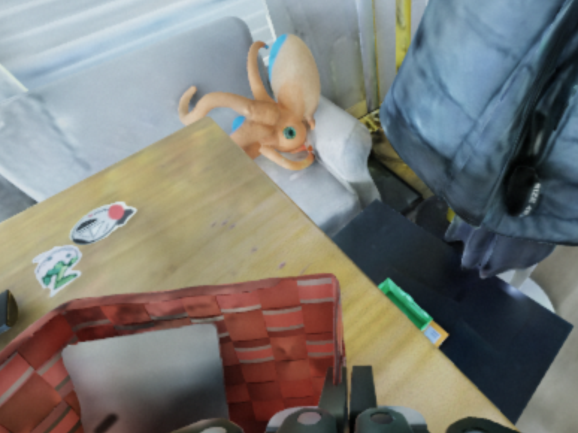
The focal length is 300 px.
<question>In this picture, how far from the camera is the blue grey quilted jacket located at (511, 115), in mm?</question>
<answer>About 276 millimetres.</answer>
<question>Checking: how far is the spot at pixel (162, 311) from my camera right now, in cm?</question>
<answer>Estimated at 15.2 centimetres.</answer>
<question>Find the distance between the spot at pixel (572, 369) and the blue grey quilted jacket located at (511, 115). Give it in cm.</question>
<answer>Straight line: 103.5 centimetres.</answer>
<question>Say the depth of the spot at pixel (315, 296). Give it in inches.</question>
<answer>Approximately 5.4 inches.</answer>
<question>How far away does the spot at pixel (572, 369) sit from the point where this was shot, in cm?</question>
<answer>About 77.4 centimetres from the camera.</answer>
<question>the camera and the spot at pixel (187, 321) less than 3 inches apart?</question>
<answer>No.</answer>
